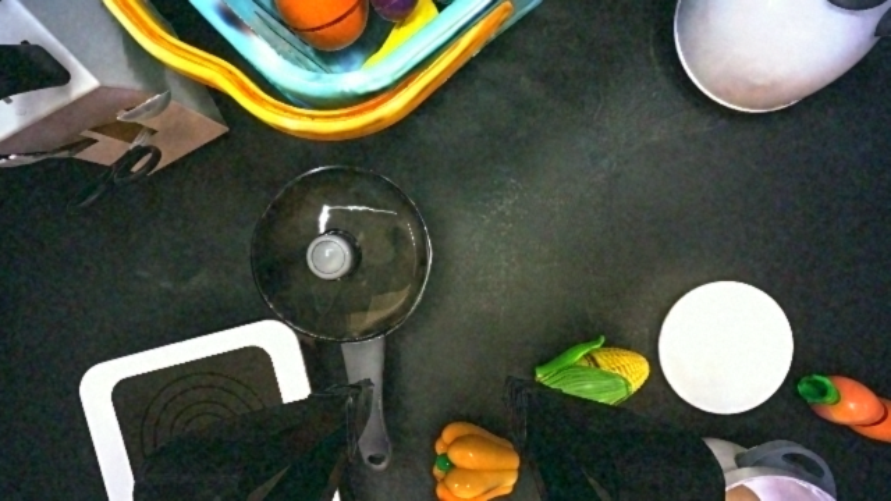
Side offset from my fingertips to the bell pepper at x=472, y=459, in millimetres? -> Right by 21 millimetres.
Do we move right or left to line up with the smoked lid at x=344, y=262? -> Left.
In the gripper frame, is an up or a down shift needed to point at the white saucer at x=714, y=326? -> Down.
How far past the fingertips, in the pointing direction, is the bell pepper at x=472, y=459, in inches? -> 2.7 inches.
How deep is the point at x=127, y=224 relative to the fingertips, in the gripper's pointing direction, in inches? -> 5.1 inches.
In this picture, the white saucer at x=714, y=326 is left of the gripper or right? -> Right.
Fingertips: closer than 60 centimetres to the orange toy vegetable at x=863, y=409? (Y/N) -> Y.
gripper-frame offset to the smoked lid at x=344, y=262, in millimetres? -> Left by 57 millimetres, up by 40 millimetres, forward by 65 millimetres.
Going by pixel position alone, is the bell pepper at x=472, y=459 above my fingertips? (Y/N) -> N.
